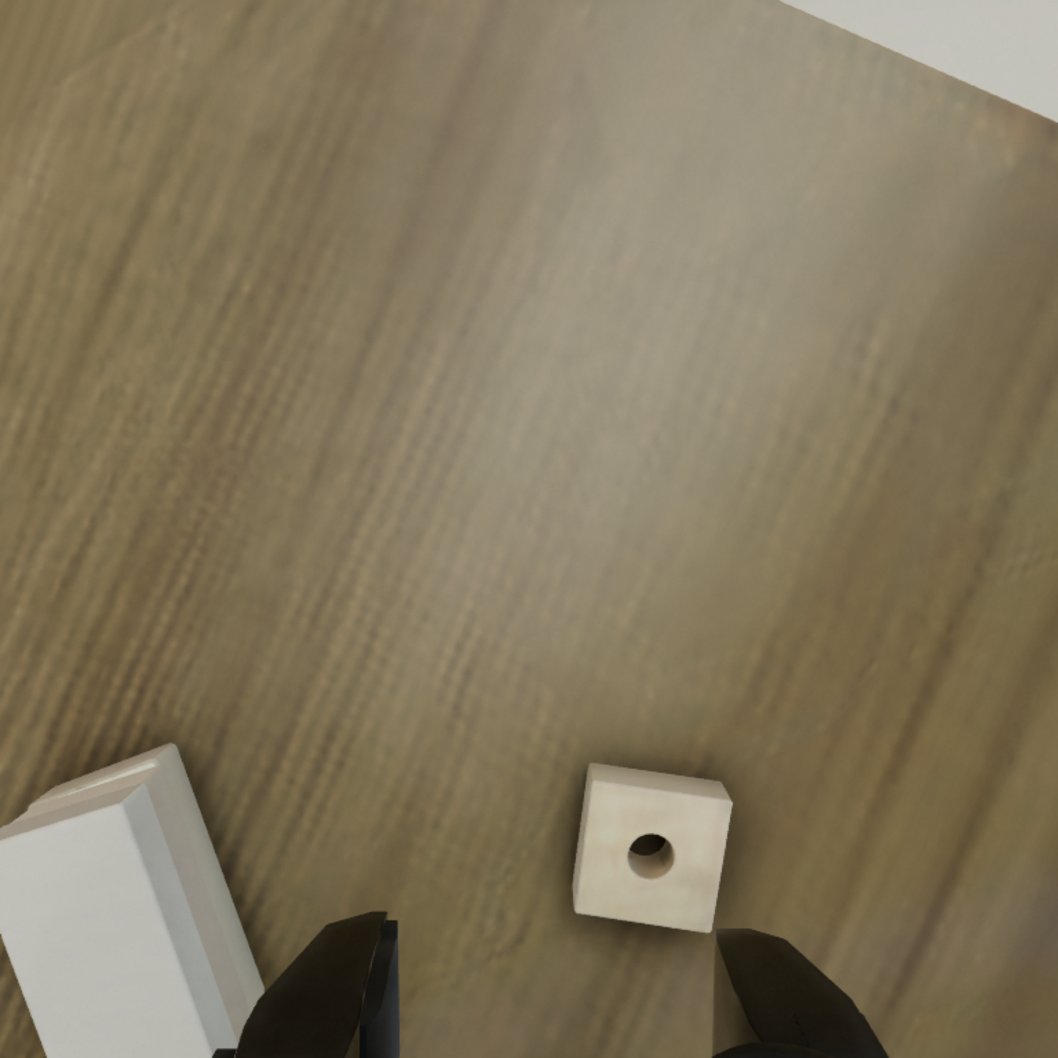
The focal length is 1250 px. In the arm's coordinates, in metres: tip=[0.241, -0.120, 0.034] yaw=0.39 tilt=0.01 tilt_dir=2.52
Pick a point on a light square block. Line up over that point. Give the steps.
Light square block: pixel (639, 802)
Going straight down, the gripper lands at: (550, 844)
Offset right in the image ≈ 0.018 m
Offset up in the image ≈ 0.015 m
Image right, in the arm's axes = (cos(yaw), sin(yaw)) = (cos(0.39), sin(0.39)) = (0.925, 0.380)
Image up, in the arm's axes = (-sin(yaw), cos(yaw)) = (-0.380, 0.925)
Move = offset right * image right + offset up * image up = 0.018 * (0.925, 0.380) + 0.015 * (-0.380, 0.925) = (0.011, 0.021) m
Goal = tip + move = (0.241, -0.120) + (0.011, 0.021) = (0.252, -0.099) m
Distance to move = sqrt(0.011^2 + 0.021^2) = 0.024 m
Already lined up (within 0.02 m)? 0.024 >= 0.02, so no
